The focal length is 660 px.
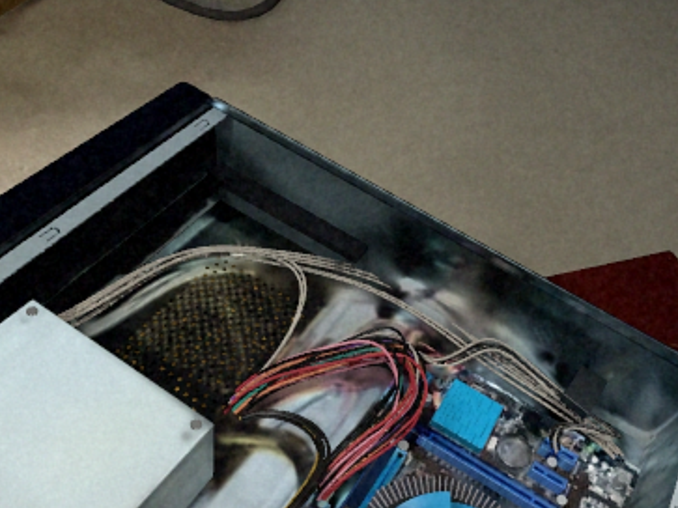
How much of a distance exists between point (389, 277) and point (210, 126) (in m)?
0.15

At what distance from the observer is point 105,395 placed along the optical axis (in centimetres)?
32.9

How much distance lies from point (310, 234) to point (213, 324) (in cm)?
8.5

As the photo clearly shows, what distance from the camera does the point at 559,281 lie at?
1.07 m

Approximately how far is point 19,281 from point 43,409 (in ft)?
0.27

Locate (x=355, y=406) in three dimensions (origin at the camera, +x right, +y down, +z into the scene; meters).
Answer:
(0.011, 0.095, 0.408)

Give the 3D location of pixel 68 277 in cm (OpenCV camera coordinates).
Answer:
(-15.1, 1.4, 39.9)

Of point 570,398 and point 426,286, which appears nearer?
point 570,398

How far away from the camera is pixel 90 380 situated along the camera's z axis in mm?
333

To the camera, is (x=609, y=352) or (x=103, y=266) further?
(x=103, y=266)

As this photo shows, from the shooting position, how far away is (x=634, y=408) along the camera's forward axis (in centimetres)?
39.4

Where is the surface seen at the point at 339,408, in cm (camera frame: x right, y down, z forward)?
(0.1, 9.5, 40.6)

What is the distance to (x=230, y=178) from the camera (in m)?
0.46

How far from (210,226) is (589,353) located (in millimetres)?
275

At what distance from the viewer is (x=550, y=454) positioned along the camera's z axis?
38.3 cm

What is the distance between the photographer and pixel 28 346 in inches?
13.43

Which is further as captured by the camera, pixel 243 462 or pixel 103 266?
pixel 103 266

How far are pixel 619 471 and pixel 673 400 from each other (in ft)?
0.19

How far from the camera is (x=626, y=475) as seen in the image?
1.265 feet

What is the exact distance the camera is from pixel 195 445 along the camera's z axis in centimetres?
31.8

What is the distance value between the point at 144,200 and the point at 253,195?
0.220ft
